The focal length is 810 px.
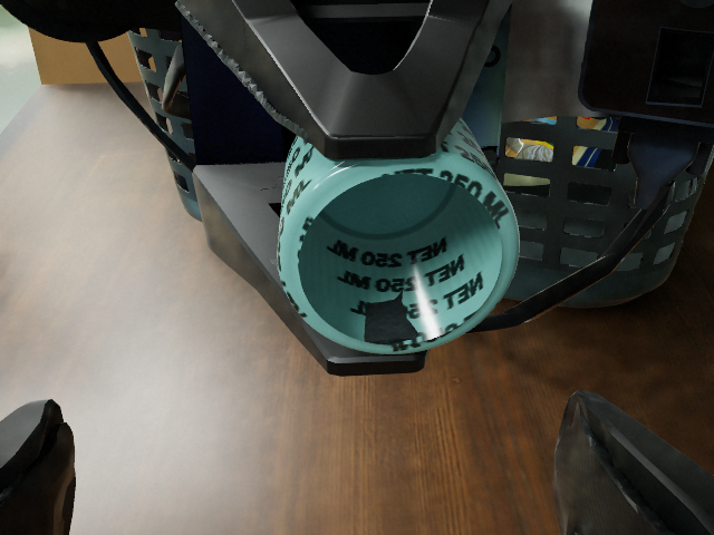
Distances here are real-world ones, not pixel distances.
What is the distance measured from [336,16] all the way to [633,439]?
0.09 m

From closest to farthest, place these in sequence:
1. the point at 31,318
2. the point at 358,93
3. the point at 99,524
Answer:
the point at 358,93 < the point at 99,524 < the point at 31,318

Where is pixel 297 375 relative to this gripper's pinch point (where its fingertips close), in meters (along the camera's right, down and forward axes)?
(-0.030, 0.042, 0.372)

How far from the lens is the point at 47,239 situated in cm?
61.0

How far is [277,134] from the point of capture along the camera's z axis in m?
0.18

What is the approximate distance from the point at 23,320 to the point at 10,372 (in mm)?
52

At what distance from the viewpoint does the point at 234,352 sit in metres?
0.49

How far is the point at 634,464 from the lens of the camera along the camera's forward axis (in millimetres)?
78

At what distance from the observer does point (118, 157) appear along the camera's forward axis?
28.49 inches

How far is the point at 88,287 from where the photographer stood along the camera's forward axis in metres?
0.56

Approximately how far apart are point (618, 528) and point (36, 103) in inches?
33.91

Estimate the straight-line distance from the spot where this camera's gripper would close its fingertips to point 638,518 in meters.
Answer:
0.04

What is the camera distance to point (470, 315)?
12.1 centimetres

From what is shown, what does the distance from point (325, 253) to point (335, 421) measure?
316mm

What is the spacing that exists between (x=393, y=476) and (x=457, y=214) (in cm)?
29.3

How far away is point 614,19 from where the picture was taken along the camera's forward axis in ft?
0.56

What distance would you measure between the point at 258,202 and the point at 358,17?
42mm

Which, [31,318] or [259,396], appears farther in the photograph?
[31,318]

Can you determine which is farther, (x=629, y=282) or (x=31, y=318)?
(x=31, y=318)

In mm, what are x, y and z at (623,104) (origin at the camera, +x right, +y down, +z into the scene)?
(59, -36, 179)

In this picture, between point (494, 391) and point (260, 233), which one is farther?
point (494, 391)

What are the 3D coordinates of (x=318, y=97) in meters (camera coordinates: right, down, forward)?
(-0.005, -0.022, 0.105)

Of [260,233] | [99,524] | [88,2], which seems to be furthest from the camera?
[99,524]

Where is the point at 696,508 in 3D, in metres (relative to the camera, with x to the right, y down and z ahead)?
(0.028, 0.020, 0.068)

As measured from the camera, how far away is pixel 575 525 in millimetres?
91

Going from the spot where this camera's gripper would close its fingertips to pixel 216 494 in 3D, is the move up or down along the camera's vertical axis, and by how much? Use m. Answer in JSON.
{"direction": "down", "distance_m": 0.092}

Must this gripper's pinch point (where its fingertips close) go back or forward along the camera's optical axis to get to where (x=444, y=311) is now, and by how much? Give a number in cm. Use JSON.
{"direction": "forward", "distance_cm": 2.4}
